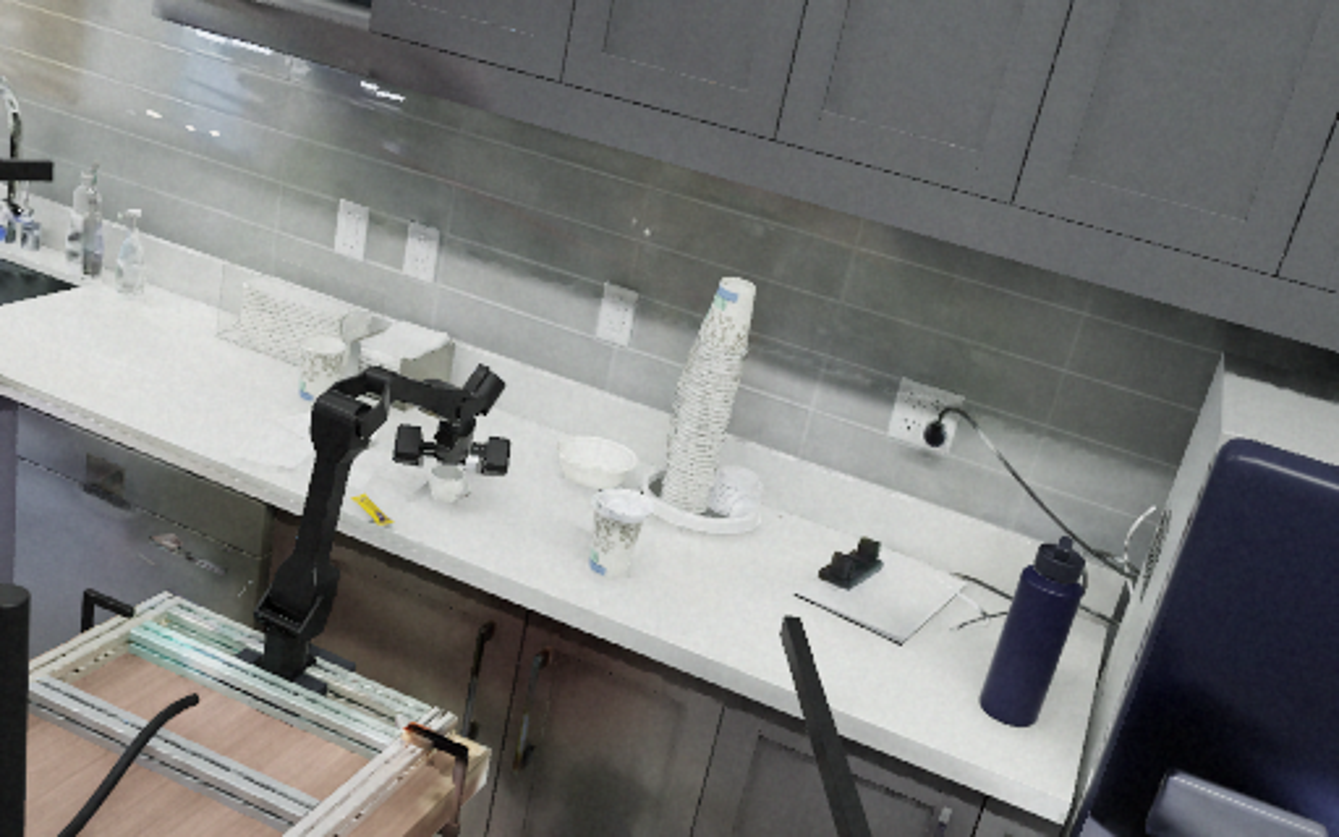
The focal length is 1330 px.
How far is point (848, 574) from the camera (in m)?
2.241
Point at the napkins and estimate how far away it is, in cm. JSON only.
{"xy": [406, 346], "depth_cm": 260.9}
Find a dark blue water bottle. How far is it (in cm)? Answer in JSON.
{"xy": [1026, 642], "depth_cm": 190.6}
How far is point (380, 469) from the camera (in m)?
2.313
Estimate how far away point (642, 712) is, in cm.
207.1
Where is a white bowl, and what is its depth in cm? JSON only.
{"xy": [613, 469], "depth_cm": 250.2}
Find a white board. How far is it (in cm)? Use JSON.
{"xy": [872, 592], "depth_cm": 225.7}
